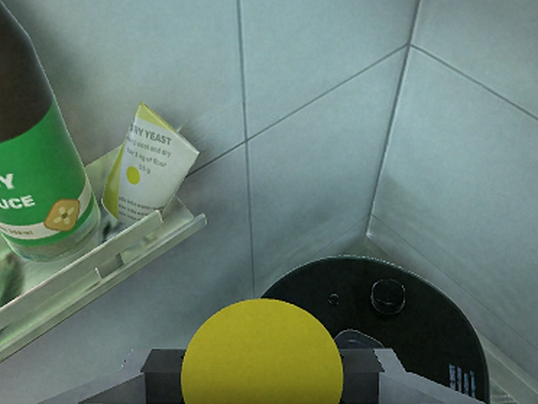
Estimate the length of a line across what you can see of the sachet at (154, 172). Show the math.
Physical span: about 4.3 cm
Endpoints: (118, 155), (179, 185)
Span in pixels = sqrt((179 - 118)^2 + (185 - 155)^2) = 68 px
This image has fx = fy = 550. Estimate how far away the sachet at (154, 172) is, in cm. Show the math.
Depth = focal length * physical span / span in pixels = 550 * 4.3 / 68 = 34.8 cm
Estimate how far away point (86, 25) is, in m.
0.324
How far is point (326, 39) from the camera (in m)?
0.489
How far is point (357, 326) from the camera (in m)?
0.555
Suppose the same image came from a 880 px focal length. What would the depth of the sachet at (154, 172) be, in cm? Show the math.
Depth = focal length * physical span / span in pixels = 880 * 4.3 / 68 = 55.6 cm
